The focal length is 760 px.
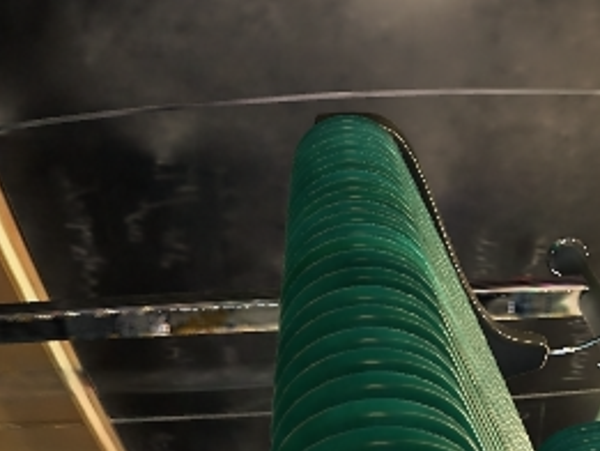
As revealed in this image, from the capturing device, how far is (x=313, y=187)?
0.837 ft

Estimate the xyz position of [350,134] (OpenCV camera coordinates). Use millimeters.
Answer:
(19, -35, 295)

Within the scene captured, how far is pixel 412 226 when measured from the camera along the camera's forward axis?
23.3cm

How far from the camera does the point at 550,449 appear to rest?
391mm

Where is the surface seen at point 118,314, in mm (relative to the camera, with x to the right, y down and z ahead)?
(-139, 64, 568)

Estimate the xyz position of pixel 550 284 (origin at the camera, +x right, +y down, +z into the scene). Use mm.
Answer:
(192, 43, 564)

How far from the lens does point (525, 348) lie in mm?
488

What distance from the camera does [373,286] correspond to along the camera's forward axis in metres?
0.184

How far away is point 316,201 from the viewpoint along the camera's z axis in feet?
0.790

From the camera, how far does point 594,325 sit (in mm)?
524

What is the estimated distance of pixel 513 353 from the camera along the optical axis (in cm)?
49.1

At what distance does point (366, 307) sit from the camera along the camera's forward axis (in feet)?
0.573
